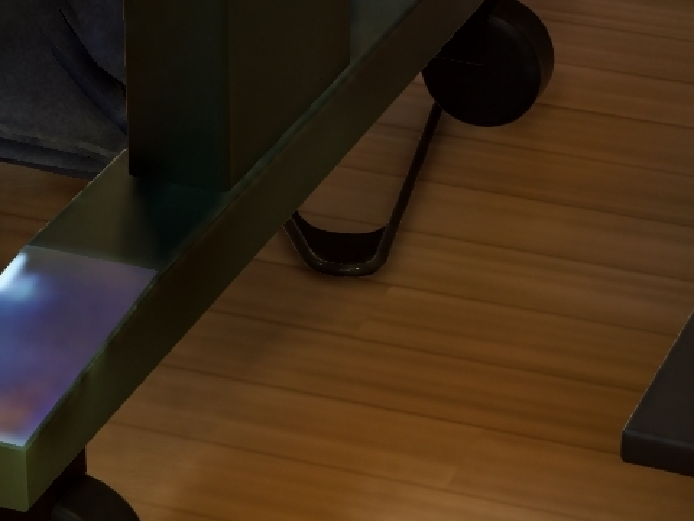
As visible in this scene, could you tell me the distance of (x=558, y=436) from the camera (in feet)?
4.567

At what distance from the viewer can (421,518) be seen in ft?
4.365

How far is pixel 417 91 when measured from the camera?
1.717m

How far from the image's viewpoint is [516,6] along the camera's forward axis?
5.435 ft

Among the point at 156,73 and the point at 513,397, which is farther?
the point at 513,397

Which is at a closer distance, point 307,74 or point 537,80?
point 307,74

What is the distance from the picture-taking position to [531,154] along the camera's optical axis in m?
1.648

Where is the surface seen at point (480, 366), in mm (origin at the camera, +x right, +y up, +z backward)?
(64, -51, -1447)

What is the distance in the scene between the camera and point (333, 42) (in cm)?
141.5

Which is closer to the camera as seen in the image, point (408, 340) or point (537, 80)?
point (408, 340)

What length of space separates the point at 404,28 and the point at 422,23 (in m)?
0.028

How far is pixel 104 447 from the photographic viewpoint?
1.380m

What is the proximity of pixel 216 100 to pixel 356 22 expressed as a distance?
0.649 feet

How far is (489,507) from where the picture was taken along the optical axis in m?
1.339

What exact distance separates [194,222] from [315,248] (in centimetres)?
24.8

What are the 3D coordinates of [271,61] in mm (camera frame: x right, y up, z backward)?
(-34, 88, -1344)

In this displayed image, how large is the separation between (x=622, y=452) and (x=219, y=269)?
24.4 centimetres
